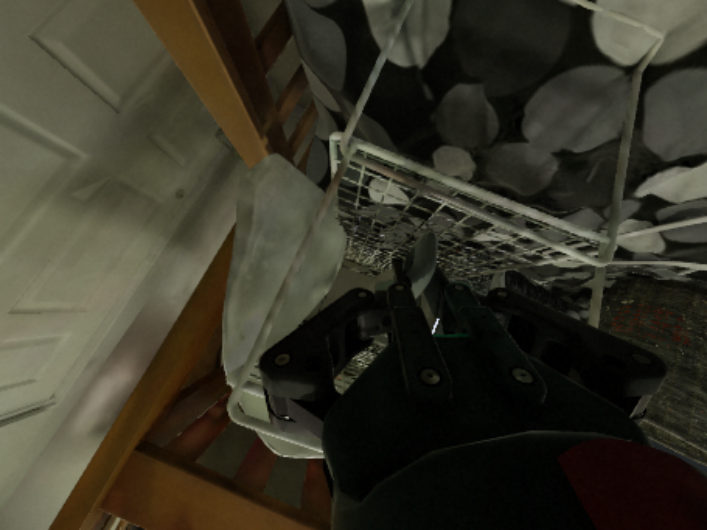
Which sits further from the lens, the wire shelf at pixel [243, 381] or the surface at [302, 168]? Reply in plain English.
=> Of the surface at [302, 168] and the wire shelf at pixel [243, 381], the more remote from the camera is the surface at [302, 168].
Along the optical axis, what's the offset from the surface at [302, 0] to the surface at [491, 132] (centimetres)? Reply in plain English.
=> The surface at [491, 132] is more remote from the camera than the surface at [302, 0] by 5.8 cm.
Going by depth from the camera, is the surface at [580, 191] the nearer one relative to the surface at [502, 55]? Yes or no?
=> No.
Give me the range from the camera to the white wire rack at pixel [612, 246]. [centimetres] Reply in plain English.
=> Looking through the camera, the white wire rack at pixel [612, 246] is about 18.6 cm away.
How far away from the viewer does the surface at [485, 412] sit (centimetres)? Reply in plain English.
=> The distance between the camera and the surface at [485, 412] comes out to 6.8 cm.
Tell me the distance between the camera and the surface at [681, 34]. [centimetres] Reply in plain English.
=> From where the picture was taken, the surface at [681, 34] is about 17.9 cm away.
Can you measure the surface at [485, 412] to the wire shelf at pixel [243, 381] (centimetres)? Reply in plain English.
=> Taking depth into account, the surface at [485, 412] and the wire shelf at pixel [243, 381] are 14.6 cm apart.
